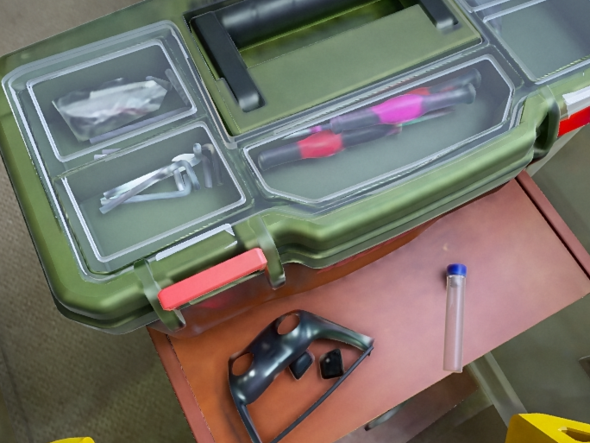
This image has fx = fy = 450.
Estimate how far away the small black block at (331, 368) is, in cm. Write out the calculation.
Physical span ≈ 2.3 cm
Edges: (328, 351), (333, 378)
Apparent span = √((333 - 328)² + (378 - 351)²) = 27 px
Distance = focal length × physical span / apparent span = 450 × 2.3 / 27 = 38.3 cm
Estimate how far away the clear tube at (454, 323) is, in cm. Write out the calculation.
Physical span ≈ 9.0 cm
Edges: (452, 372), (457, 274)
Apparent span = √((457 - 452)² + (372 - 274)²) = 98 px
Distance = focal length × physical span / apparent span = 450 × 9.0 / 98 = 41.3 cm
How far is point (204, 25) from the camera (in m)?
0.27
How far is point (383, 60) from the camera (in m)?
0.27
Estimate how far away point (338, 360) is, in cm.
39.7
